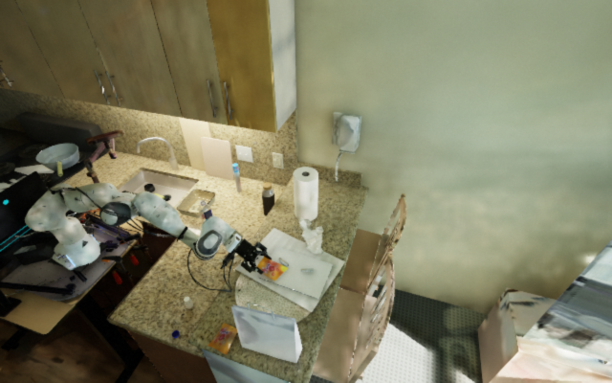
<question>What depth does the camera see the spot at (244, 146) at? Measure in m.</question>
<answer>2.08</answer>
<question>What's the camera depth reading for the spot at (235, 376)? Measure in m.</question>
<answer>1.36</answer>
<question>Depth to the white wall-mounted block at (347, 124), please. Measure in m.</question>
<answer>1.70</answer>
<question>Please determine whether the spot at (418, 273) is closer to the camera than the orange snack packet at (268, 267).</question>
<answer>No</answer>
